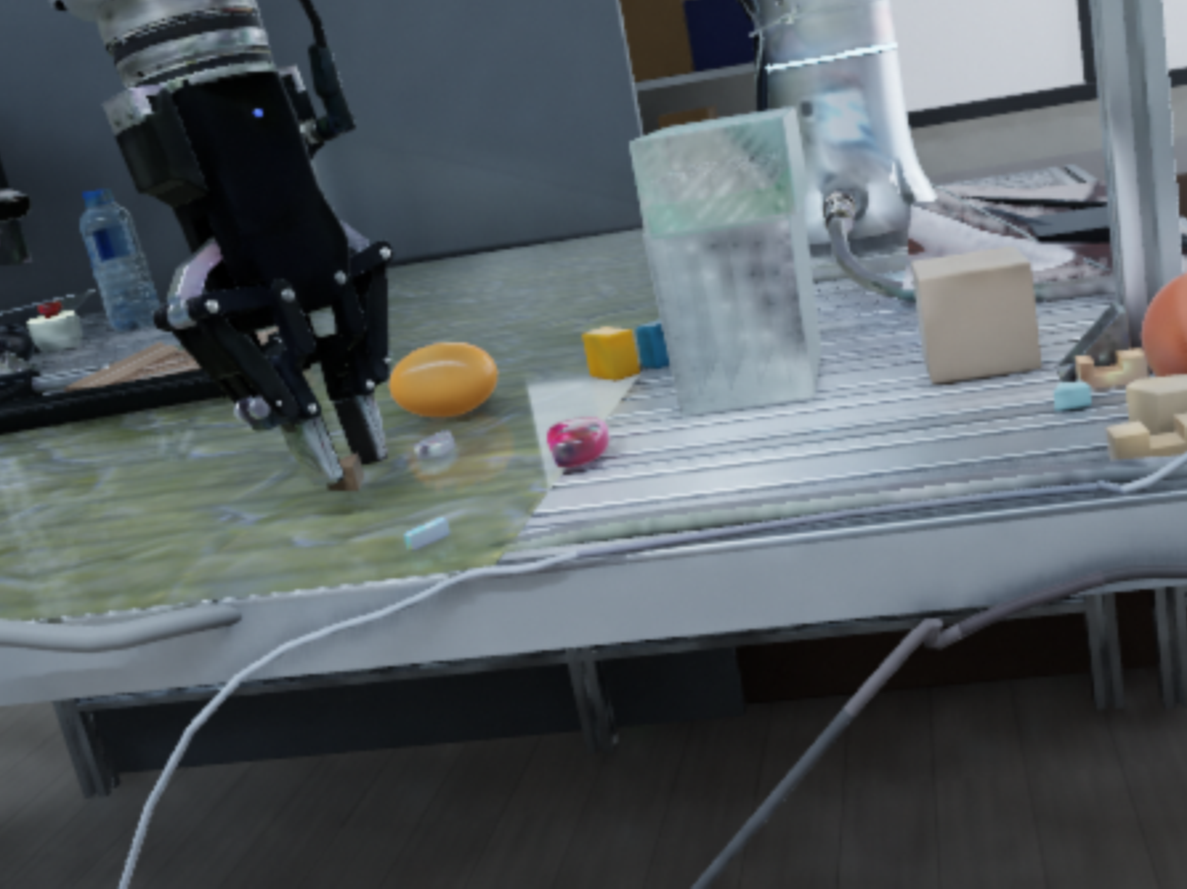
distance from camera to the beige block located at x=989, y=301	27 inches.
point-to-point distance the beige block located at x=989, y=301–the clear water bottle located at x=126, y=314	48 inches.
